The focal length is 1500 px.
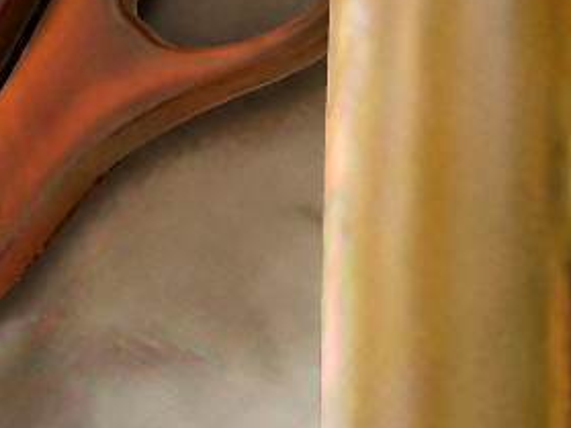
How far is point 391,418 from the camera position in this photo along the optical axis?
0.10m

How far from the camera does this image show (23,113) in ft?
0.81

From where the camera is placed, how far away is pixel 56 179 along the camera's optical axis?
0.24 m

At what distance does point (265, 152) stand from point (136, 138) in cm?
2.2

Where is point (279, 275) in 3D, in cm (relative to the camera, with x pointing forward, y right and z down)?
(25.1, -0.1, 1.0)

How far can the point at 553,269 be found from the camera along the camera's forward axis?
0.341ft

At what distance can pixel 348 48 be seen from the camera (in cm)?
11.3

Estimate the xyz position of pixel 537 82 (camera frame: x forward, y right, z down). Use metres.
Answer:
(0.107, 0.018, -0.009)

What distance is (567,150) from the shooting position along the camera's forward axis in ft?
0.35

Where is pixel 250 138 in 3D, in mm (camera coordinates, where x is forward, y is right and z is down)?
(257, -6, -13)

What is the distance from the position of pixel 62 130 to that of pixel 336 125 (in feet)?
0.45

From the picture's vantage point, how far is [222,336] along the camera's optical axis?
0.815 feet

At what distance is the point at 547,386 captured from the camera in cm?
10.1

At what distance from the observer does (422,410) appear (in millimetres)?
101
